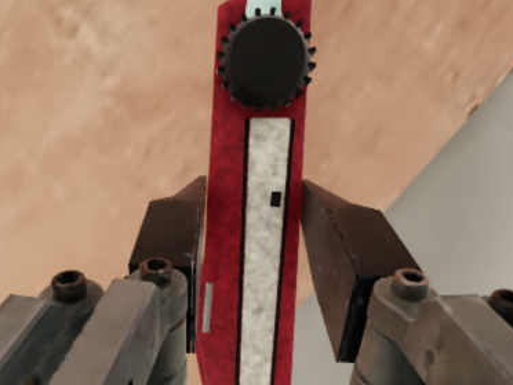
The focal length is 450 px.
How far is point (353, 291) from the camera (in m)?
0.078
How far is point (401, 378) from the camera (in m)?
0.071
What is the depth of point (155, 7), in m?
0.192
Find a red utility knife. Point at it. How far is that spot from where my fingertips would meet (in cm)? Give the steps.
Where the fingertips would meet: pixel (252, 186), depth ≈ 13.4 cm
Red utility knife: pixel (277, 33), depth ≈ 11.3 cm
Ahead = object depth - fingertip depth = 11.3 - 13.4 = -2.1 cm
Right of the fingertips ≈ 0.4 cm
Down from the fingertips ≈ -3.6 cm
Straight-line distance = √(ahead² + right² + down²) = √((-2.1)² + 0.4² + (-3.6)²) = 4.2 cm
